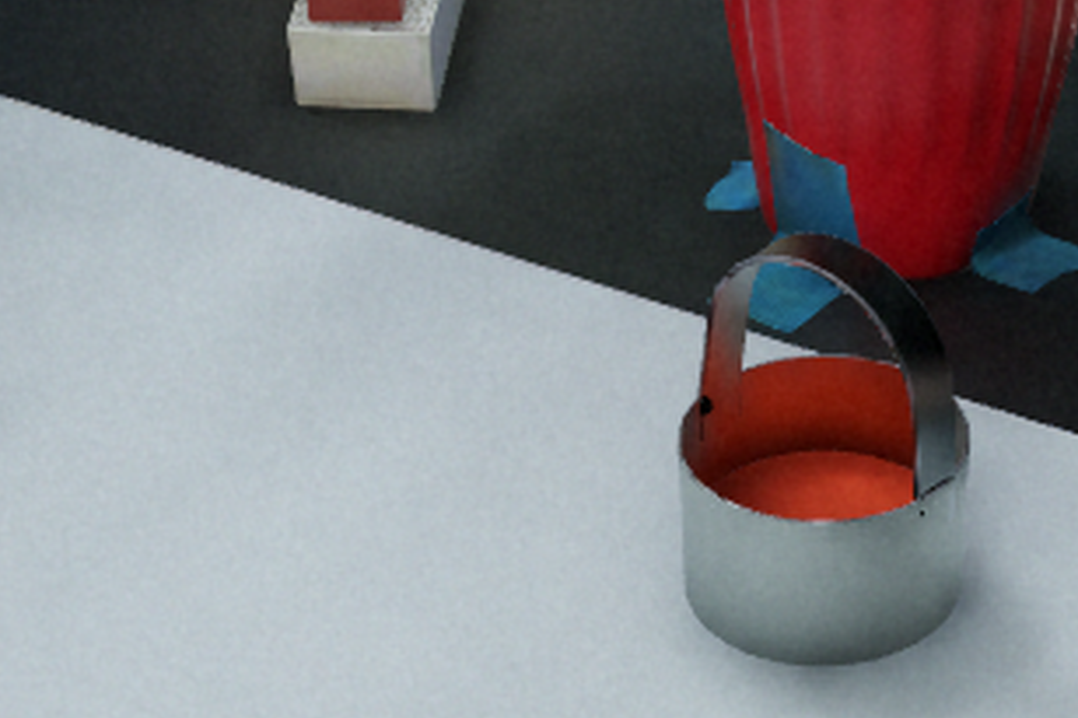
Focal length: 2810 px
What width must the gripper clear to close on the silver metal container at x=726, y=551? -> 0.056 meters
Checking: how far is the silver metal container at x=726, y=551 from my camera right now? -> 0.522 meters
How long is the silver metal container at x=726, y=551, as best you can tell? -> 0.081 meters
